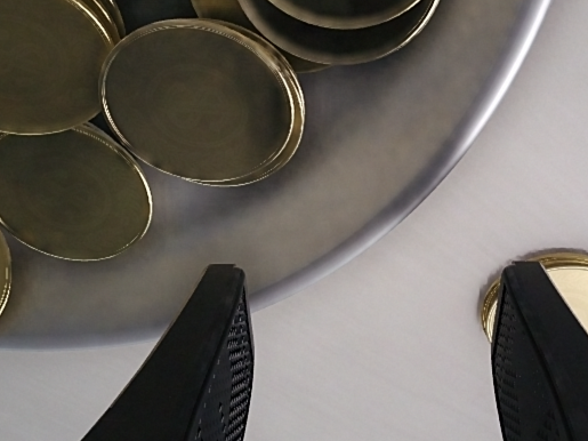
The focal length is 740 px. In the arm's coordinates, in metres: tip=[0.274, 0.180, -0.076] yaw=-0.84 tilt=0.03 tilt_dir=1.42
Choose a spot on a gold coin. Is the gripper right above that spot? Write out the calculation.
Gold coin: at (50, 182)
Where the gripper would land: (374, 242)
Error right in the picture ~ -0.063 m
Error up in the picture ~ 0.003 m
Picture right, in the arm's axes = (cos(yaw), sin(yaw)) = (cos(-0.84), sin(-0.84)) = (0.667, -0.745)
Picture up, in the arm's axes = (-sin(yaw), cos(yaw)) = (0.745, 0.667)
Move = error right * picture right + error up * picture up = -0.063 * (0.667, -0.745) + 0.003 * (0.745, 0.667) = (-0.040, 0.049) m
New position = tip + move = (0.274, 0.180) + (-0.040, 0.049) = (0.234, 0.229) m
Distance to move = sqrt((-0.040)**2 + 0.049**2) = 0.063 m
Lined up (within 0.02 m)? 0.063 >= 0.02, so no
